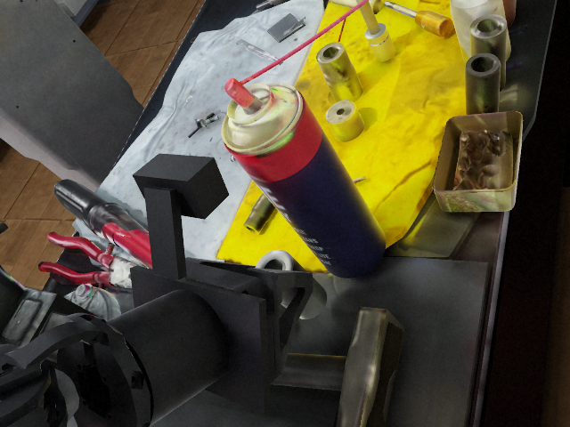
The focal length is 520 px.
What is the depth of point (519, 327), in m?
1.022
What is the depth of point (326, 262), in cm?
41.7
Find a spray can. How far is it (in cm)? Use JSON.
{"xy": [297, 150], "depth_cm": 31.5}
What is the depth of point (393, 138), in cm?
49.3
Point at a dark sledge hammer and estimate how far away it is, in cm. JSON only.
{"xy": [355, 374], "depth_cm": 34.1}
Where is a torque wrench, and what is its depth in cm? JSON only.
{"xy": [87, 208], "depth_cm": 59.3}
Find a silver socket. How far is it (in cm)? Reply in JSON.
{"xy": [341, 84], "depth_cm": 53.1}
